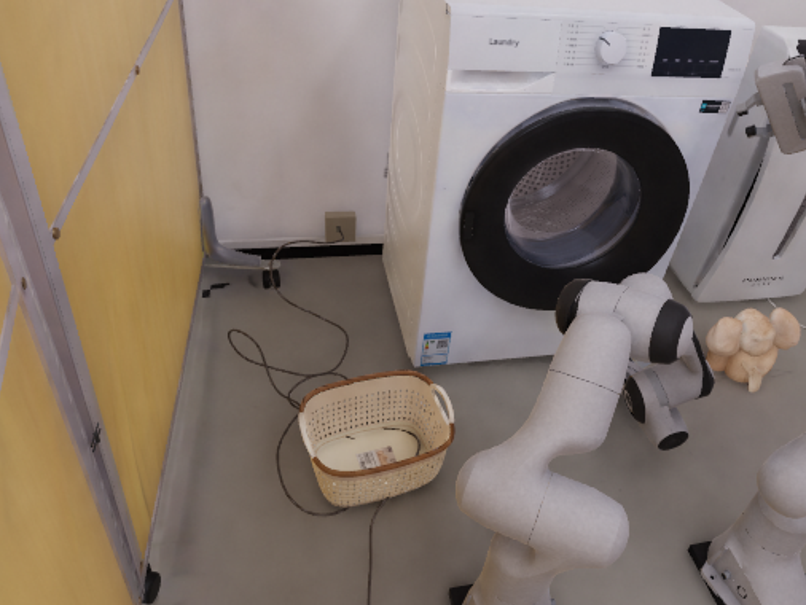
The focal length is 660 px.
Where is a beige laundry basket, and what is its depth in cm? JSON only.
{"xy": [379, 473], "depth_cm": 125.4}
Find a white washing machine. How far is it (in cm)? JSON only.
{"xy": [558, 155], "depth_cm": 129.0}
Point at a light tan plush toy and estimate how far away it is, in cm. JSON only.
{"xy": [731, 343], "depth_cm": 166.7}
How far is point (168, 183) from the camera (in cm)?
130.1
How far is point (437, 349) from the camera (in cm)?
158.6
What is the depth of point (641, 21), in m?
1.193
